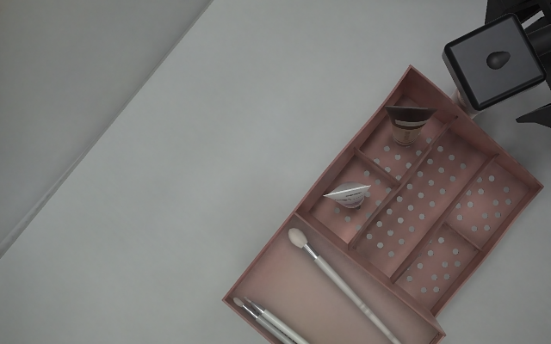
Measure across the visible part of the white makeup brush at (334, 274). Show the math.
Real size ≈ 11.8 cm
Endpoints: (289, 229), (388, 328)
Size in pixels = √((388 - 289)² + (328 - 229)²) = 140 px
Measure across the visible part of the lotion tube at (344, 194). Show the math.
Real size ≈ 2.2 cm
Endpoints: (340, 203), (352, 181)
Size in pixels = √((352 - 340)² + (203 - 181)²) = 25 px
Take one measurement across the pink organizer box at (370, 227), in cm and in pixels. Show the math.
Real size ≈ 17.5 cm
Endpoints: (314, 183), (454, 294)
Size in pixels = √((454 - 314)² + (294 - 183)²) = 179 px
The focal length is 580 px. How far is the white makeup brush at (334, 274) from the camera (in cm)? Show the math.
Distance from the camera = focal length · real size / size in pixels = 580 · 11.8 / 140 = 48.9 cm
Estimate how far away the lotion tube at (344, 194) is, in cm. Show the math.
Distance from the camera = focal length · real size / size in pixels = 580 · 2.2 / 25 = 51.0 cm
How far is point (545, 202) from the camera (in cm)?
57.1
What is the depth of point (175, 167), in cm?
63.2
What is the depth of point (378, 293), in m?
0.500
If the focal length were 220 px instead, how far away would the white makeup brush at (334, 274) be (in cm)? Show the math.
Distance from the camera = focal length · real size / size in pixels = 220 · 11.8 / 140 = 18.5 cm
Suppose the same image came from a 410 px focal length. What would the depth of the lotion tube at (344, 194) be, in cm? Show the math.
Distance from the camera = focal length · real size / size in pixels = 410 · 2.2 / 25 = 36.1 cm
